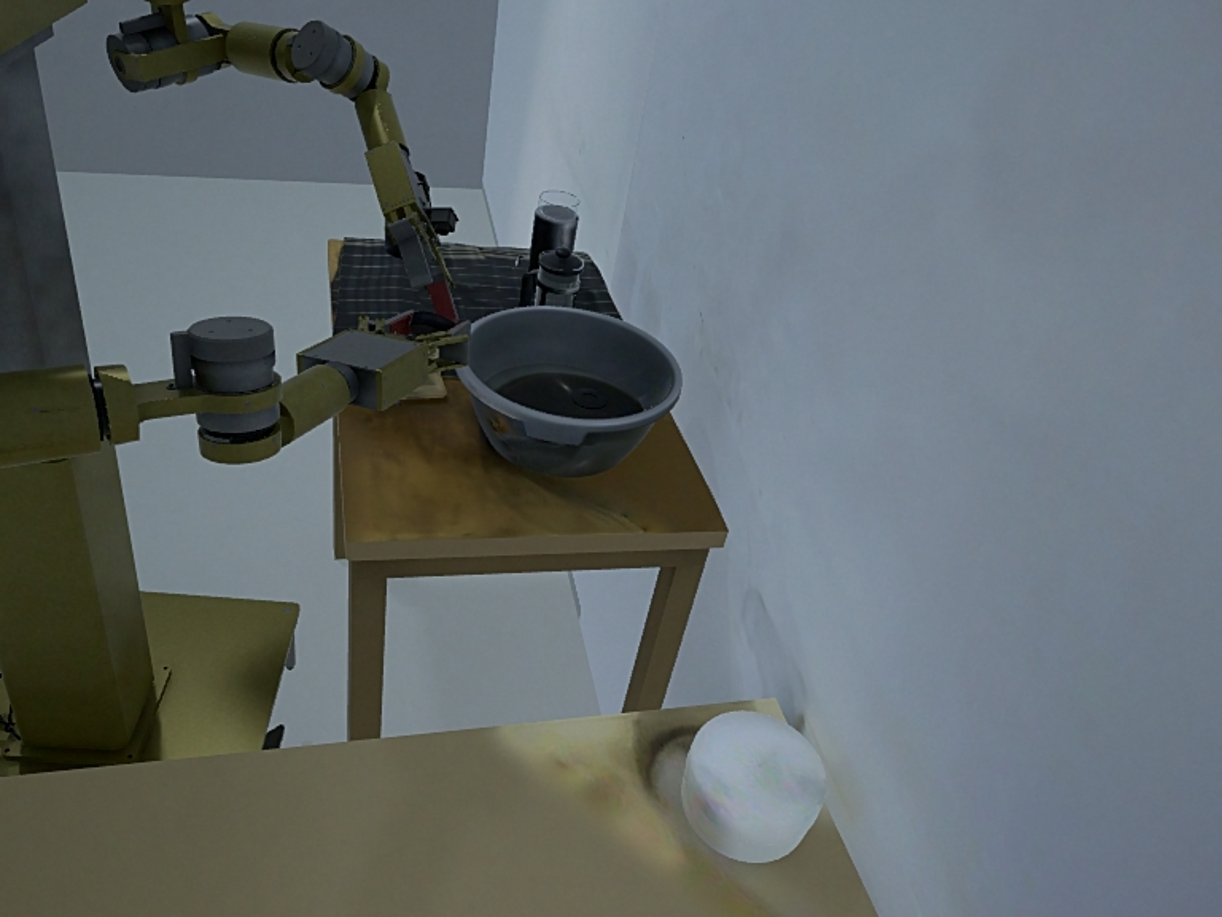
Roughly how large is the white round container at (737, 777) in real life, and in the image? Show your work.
Real size ≈ 14.0 cm
Opposite edges: (718, 851), (784, 721)
Size in the image = √((784 - 718)² + (851 - 721)²) = 146 px
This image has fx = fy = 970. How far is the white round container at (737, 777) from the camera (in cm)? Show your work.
Depth = focal length × real size / size in the image = 970 × 14.0 / 146 = 93.0 cm
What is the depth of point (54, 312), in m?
1.023
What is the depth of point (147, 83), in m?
1.276
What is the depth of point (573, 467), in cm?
128.5
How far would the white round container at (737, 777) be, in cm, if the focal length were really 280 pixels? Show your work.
Depth = focal length × real size / size in the image = 280 × 14.0 / 146 = 26.8 cm
